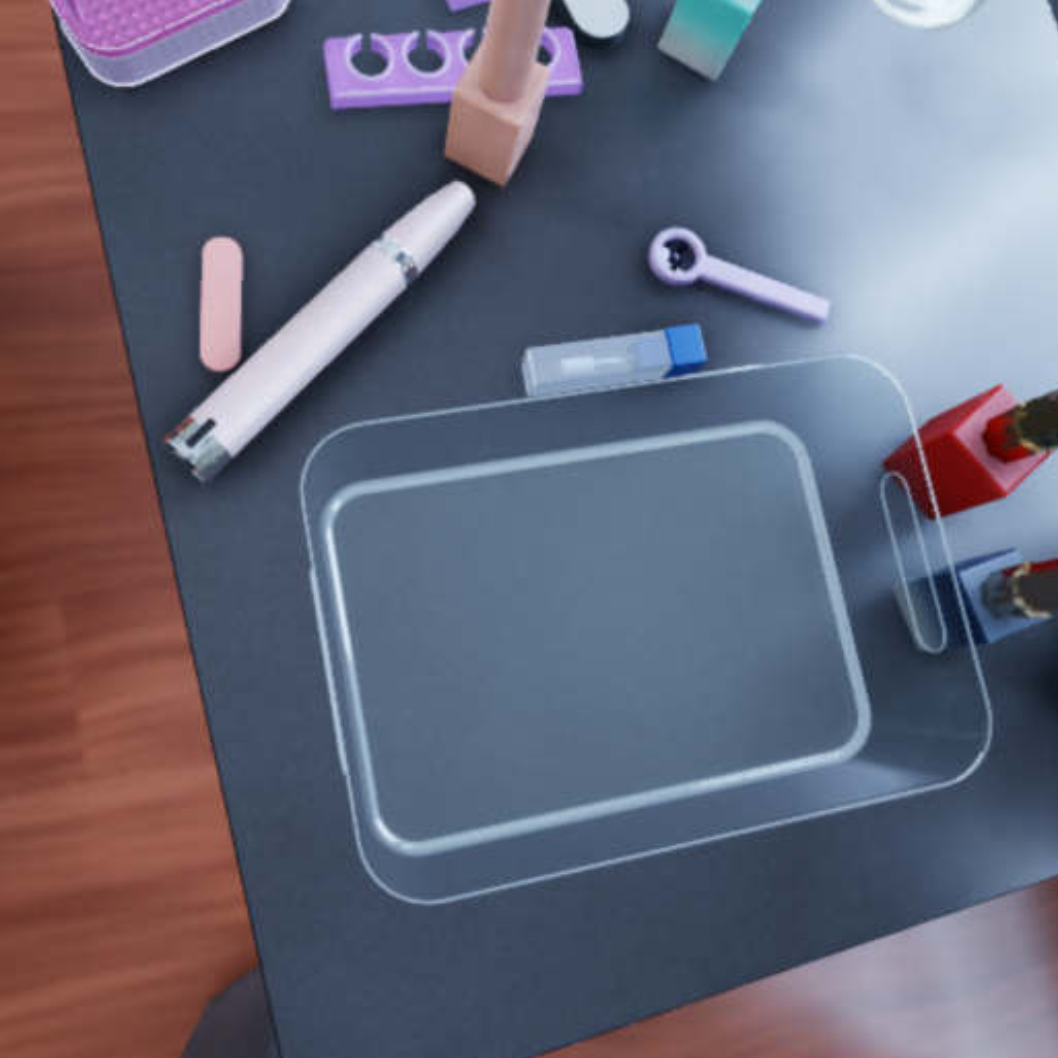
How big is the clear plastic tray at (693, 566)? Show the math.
Actual size ~ 19.2 cm
Opposite edges: (326, 678), (948, 550)
Size in the image = sqrt((948 - 326)**2 + (678 - 550)**2) = 635 px
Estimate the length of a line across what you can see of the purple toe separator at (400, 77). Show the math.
Actual size ~ 2.5 cm
Opposite edges: (398, 35), (402, 104)
Size in the image = sqrt((402 - 398)**2 + (104 - 35)**2) = 69 px
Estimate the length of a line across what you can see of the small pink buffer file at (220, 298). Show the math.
Actual size ~ 4.9 cm
Opposite edges: (220, 237), (220, 370)
Size in the image = 370 - 237 = 133 px
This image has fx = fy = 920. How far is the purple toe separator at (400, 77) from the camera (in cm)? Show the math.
Distance = focal length * actual size / size in the image = 920 * 2.5 / 69 = 33.3 cm
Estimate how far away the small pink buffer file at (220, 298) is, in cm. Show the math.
Distance = focal length * actual size / size in the image = 920 * 4.9 / 133 = 33.9 cm
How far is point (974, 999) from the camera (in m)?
1.07
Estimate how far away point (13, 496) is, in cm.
101.2
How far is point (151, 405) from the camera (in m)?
0.31
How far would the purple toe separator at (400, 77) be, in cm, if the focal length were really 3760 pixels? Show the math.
Distance = focal length * actual size / size in the image = 3760 * 2.5 / 69 = 136.2 cm
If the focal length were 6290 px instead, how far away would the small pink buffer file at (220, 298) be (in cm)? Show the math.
Distance = focal length * actual size / size in the image = 6290 * 4.9 / 133 = 231.7 cm
